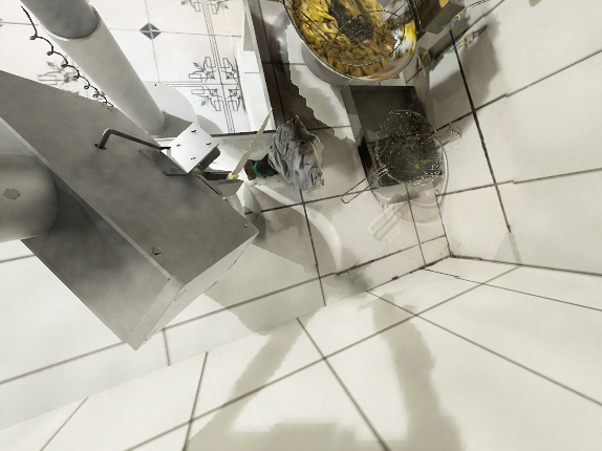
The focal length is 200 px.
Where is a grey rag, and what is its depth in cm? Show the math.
Pixel: (293, 150)
Edge pixels: (275, 131), (323, 184)
Size in the image = sqrt((323 - 275)^2 + (184 - 131)^2) = 72 px
Real size ≈ 29.6 cm
Distance = focal length * real size / size in the image = 200 * 29.6 / 72 = 82.2 cm
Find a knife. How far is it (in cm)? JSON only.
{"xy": [263, 126], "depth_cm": 22.7}
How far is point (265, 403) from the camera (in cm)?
42.5
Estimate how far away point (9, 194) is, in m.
0.073
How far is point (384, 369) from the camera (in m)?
0.445
